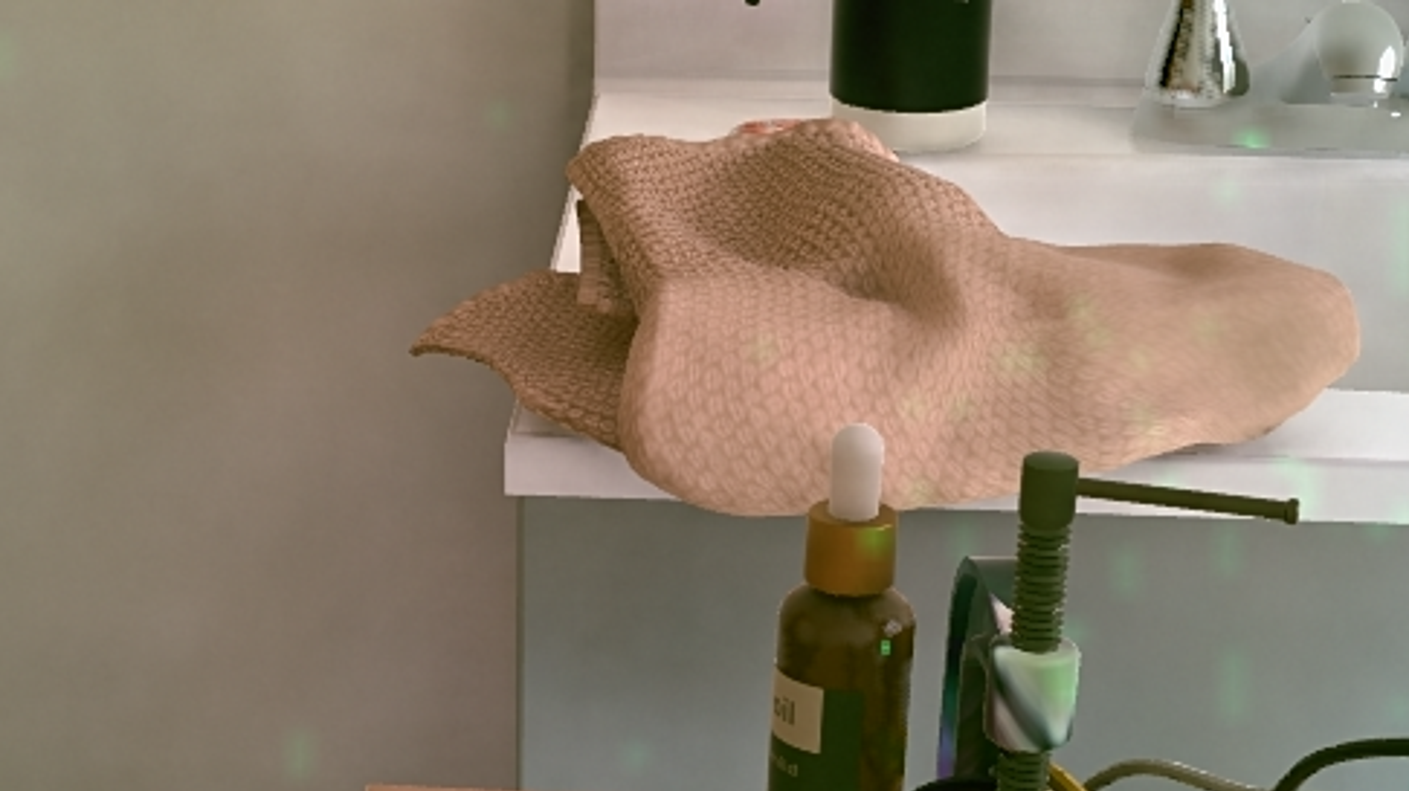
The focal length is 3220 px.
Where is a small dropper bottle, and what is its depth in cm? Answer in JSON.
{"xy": [827, 673], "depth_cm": 80.5}
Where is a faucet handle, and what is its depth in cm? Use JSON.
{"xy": [1198, 70], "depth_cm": 131.6}
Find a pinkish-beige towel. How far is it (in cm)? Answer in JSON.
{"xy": [798, 282], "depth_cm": 97.9}
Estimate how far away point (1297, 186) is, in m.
1.303
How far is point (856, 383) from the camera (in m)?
0.949
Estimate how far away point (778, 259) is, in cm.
101.7
